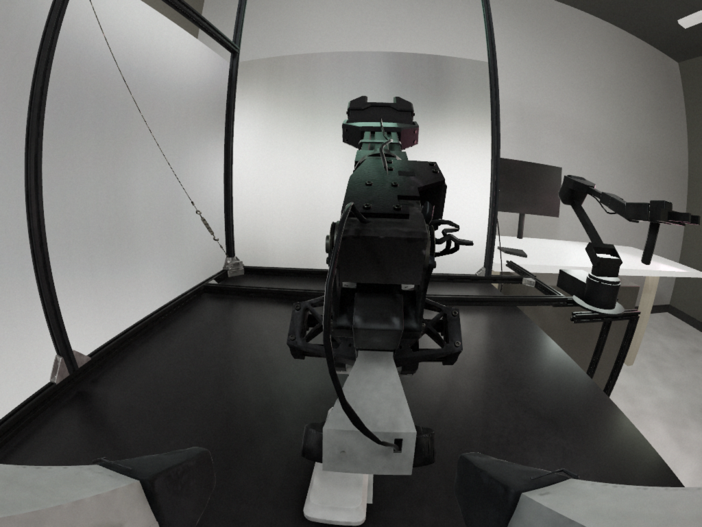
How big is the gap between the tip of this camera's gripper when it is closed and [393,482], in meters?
0.212

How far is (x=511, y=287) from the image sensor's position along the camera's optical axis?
1.249 m

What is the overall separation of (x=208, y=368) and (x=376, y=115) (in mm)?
428

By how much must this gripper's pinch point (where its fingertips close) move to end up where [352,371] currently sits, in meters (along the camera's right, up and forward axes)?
(0.006, -0.018, 0.127)

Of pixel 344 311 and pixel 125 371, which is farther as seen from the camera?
pixel 125 371

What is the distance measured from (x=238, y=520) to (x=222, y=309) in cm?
46.1

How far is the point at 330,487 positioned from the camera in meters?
0.196

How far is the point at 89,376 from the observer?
0.306m

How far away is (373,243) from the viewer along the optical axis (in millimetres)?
148

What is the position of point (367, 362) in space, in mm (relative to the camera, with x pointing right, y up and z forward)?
(11, -66, 197)

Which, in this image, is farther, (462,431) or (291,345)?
(462,431)

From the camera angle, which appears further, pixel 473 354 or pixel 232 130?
pixel 232 130

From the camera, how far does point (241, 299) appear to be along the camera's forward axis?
643 mm

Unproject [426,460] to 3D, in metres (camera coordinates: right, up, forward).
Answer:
(0.048, -0.123, 0.160)

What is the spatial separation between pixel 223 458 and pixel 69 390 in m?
0.263

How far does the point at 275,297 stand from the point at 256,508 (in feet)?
1.617

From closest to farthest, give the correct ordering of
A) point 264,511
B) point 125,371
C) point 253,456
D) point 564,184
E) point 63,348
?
point 264,511, point 253,456, point 63,348, point 125,371, point 564,184

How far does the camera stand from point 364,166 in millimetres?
212

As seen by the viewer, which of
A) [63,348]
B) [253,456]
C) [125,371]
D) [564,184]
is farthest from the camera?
[564,184]

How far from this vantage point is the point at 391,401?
17.4 cm

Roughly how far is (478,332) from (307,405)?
0.333 metres

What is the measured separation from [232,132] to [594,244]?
3.232 ft

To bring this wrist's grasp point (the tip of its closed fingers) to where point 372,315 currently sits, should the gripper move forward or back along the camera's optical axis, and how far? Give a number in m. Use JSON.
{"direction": "forward", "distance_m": 0.109}

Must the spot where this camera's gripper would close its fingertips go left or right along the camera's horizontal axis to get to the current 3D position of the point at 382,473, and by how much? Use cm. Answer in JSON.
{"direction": "right", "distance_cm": 2.4}

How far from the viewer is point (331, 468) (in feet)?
0.524

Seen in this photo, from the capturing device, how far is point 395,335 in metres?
0.174

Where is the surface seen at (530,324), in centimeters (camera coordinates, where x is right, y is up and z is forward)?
(35.7, -12.0, 52.4)
